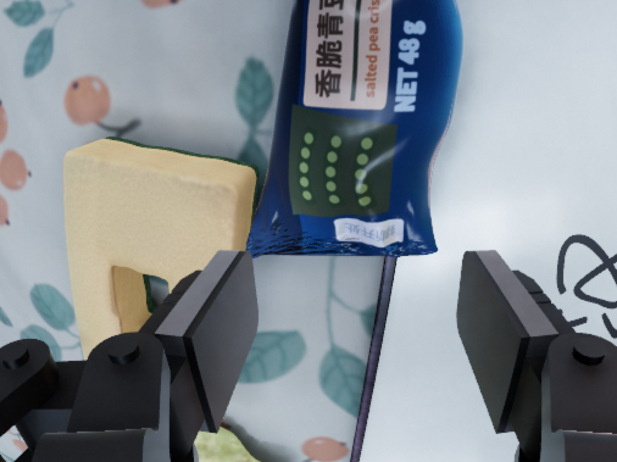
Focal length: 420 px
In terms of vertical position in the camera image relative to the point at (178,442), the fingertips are further up.
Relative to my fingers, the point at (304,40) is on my left.
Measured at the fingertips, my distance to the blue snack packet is 6 cm.
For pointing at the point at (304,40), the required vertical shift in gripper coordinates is up.
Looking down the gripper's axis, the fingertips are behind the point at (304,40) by 4 cm.
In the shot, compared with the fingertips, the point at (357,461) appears lower.
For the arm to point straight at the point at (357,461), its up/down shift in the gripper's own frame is 14 cm down.
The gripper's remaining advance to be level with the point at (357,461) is 6 cm.
